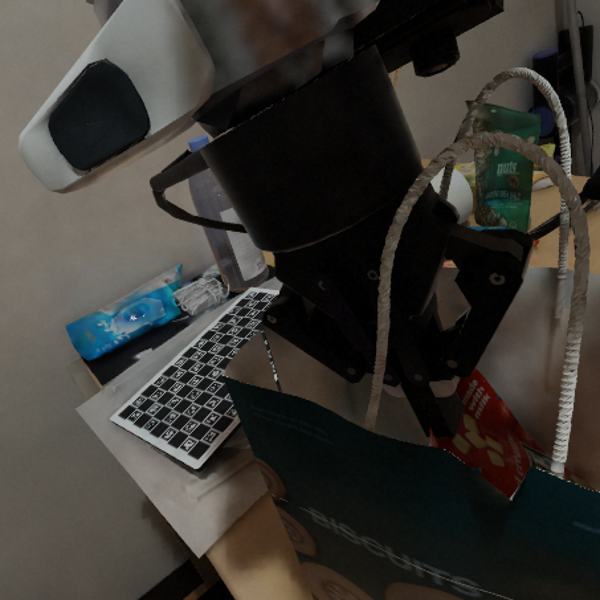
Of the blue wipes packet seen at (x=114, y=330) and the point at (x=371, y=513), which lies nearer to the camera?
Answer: point at (x=371, y=513)
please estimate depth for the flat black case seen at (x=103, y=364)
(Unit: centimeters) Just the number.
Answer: 73.4
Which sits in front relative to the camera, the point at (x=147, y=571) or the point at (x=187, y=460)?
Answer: point at (x=187, y=460)
